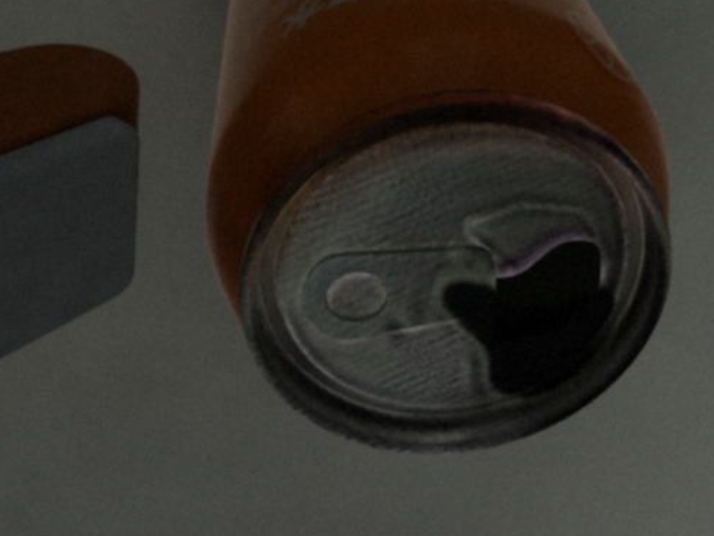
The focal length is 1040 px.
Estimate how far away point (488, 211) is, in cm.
13.1
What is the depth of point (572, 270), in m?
0.136
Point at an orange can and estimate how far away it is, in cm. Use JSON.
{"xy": [363, 238], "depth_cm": 13.0}
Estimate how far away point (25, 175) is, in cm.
9.8
